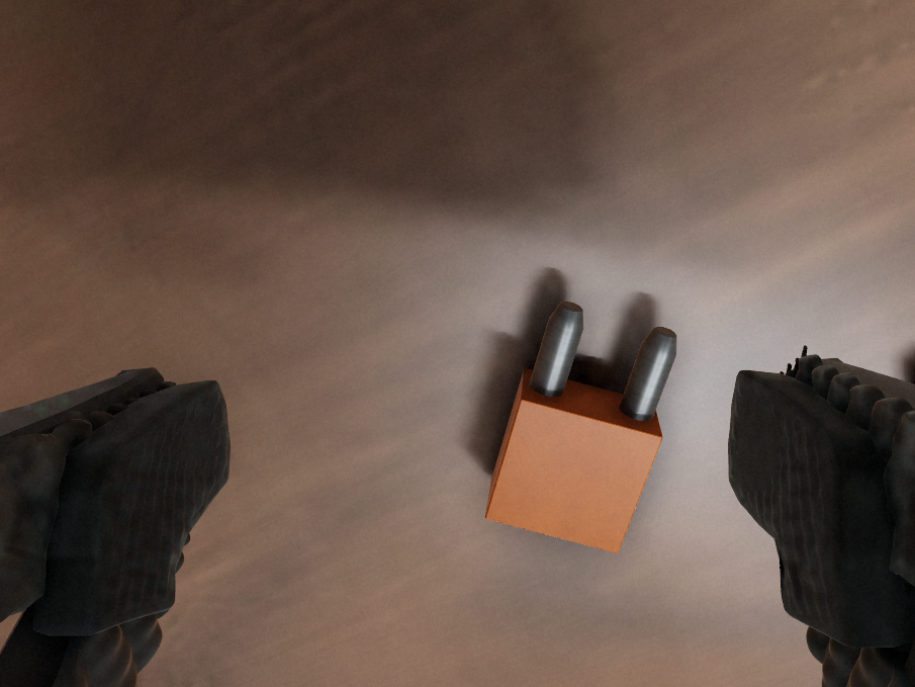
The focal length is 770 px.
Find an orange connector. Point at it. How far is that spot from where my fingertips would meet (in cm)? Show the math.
Where the fingertips would meet: pixel (476, 429), depth ≈ 7.9 cm
Orange connector: pixel (540, 471), depth ≈ 11.7 cm
Ahead = object depth - fingertip depth = 11.7 - 7.9 = 3.8 cm
Right of the fingertips ≈ 0.9 cm
Down from the fingertips ≈ 1.0 cm
Distance = √(ahead² + right² + down²) = √(3.8² + 0.9² + 1.0²) = 4.0 cm
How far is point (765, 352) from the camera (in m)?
0.120
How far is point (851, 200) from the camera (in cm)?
11.1
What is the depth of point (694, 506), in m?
0.132
